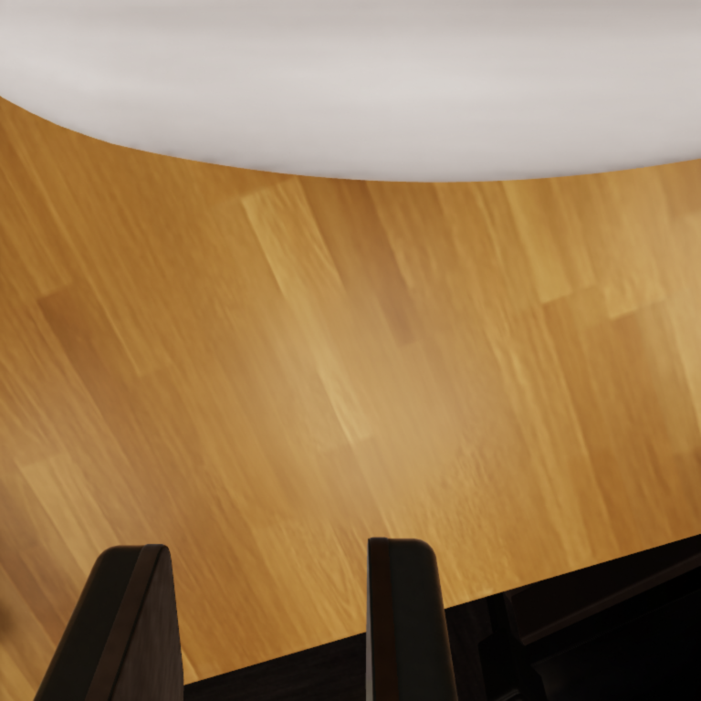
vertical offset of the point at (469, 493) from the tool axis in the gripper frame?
down 17.4 cm
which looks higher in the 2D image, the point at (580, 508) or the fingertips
the point at (580, 508)
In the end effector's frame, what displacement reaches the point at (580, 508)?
right 12.4 cm / down 18.2 cm / forward 28.6 cm
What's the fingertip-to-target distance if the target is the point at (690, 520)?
roughly 38.6 cm
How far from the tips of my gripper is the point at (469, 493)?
roughly 34.3 cm
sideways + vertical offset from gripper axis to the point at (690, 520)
right 18.1 cm / down 18.9 cm
